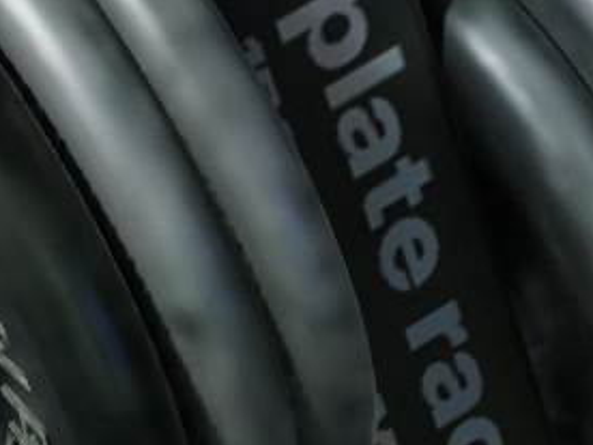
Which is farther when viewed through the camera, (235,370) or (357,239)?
(357,239)

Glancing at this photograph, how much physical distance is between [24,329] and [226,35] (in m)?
0.059

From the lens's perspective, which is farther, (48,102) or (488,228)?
(488,228)

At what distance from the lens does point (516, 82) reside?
786mm

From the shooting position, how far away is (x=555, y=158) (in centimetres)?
78.4

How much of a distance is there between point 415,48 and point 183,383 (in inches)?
3.78

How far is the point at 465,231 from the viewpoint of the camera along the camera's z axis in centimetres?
81.3

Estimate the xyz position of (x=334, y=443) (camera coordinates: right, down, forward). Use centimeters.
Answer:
(0.7, 3.8, 74.8)

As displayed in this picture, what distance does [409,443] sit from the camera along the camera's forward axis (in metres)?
0.827

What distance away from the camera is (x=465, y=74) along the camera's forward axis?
79.1 centimetres

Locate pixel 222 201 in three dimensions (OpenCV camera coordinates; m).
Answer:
(-0.012, -0.004, 0.716)

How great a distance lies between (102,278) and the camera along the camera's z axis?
2.313ft

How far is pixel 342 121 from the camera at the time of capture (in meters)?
0.787

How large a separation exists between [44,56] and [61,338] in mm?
46

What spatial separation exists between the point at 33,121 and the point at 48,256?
0.023 metres

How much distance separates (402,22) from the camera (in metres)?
0.785
